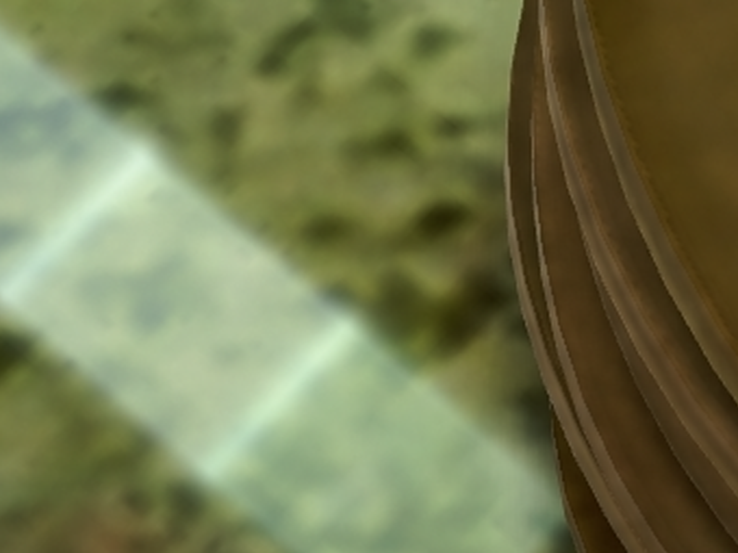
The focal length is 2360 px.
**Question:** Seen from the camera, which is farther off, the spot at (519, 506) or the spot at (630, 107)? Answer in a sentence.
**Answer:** Of the spot at (519, 506) and the spot at (630, 107), the one with the larger depth is the spot at (519, 506).

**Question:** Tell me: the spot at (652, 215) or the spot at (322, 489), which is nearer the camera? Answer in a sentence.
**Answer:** Of the spot at (652, 215) and the spot at (322, 489), the camera is closer to the spot at (652, 215).

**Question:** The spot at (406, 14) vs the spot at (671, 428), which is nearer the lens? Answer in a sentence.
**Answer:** Depth-wise, of the spot at (406, 14) and the spot at (671, 428), the nearer is the spot at (671, 428).

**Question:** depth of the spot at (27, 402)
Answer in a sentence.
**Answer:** The z-distance from the camera to the spot at (27, 402) is 29.0 cm.

